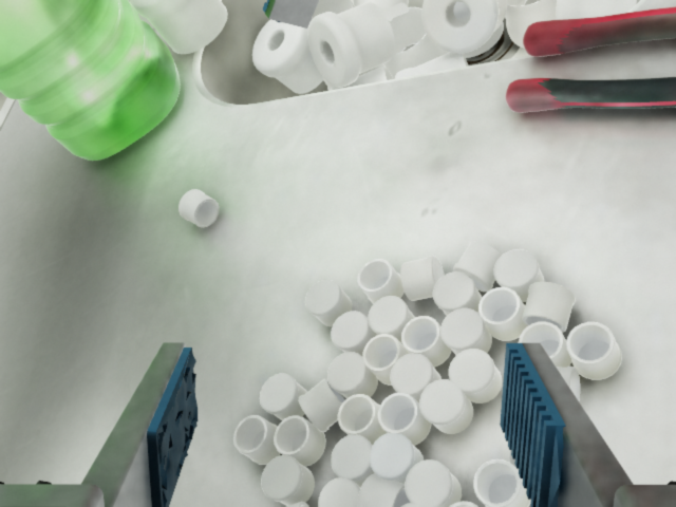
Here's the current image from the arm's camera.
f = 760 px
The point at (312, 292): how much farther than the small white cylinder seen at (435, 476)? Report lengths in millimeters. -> 80 millimeters
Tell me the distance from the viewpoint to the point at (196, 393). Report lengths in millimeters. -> 419 millimeters
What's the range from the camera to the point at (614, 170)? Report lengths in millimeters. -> 374 millimeters
